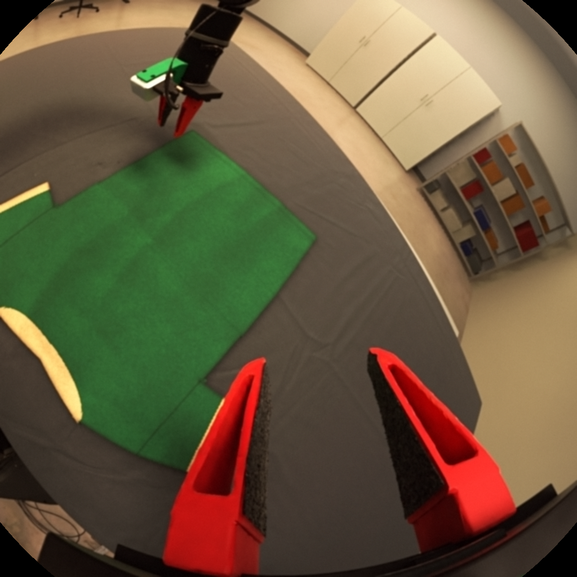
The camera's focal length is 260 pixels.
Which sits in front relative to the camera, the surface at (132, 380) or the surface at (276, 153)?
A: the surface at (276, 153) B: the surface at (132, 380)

B: the surface at (132, 380)

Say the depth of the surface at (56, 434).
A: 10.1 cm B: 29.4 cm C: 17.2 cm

C: 17.2 cm

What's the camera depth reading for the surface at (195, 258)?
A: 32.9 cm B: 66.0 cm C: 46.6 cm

A: 32.9 cm

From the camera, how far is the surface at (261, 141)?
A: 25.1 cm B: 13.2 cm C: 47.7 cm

C: 47.7 cm

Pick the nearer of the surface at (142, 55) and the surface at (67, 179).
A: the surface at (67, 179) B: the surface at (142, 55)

A: the surface at (67, 179)

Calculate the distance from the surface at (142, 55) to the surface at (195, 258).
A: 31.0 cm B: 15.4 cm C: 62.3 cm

C: 62.3 cm

